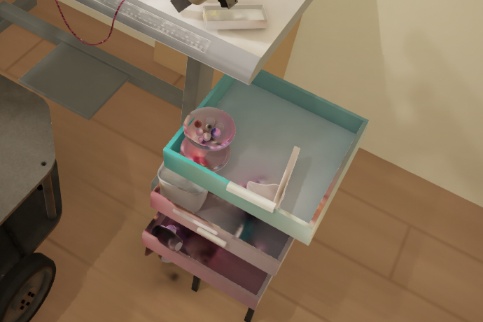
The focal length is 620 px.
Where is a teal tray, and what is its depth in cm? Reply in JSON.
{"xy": [292, 167], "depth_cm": 115.3}
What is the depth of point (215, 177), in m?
1.130
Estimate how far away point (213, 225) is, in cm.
125.2
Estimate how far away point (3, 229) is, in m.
1.411
